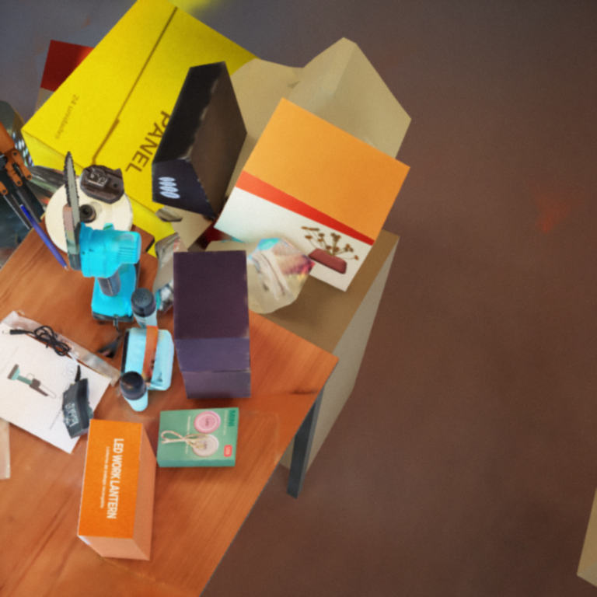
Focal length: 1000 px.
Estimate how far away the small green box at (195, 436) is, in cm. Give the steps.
Real size ≈ 12.3 cm
Edge pixels: (158, 437), (236, 436)
Size in pixels = √((236 - 158)² + (437 - 436)²) = 78 px
Distance = focal length × real size / size in pixels = 1000 × 12.3 / 78 = 157.7 cm
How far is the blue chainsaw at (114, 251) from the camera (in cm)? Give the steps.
Real size ≈ 10.6 cm
Edge pixels: (68, 257), (140, 248)
Size in pixels = √((140 - 68)² + (257 - 248)²) = 73 px
Distance = focal length × real size / size in pixels = 1000 × 10.6 / 73 = 145.2 cm
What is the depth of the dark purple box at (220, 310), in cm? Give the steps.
Real size ≈ 10.5 cm
Edge pixels: (173, 312), (248, 310)
Size in pixels = √((248 - 173)² + (312 - 310)²) = 75 px
Distance = focal length × real size / size in pixels = 1000 × 10.5 / 75 = 140.0 cm
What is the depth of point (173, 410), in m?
1.585
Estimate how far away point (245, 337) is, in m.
1.393
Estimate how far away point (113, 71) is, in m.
2.209
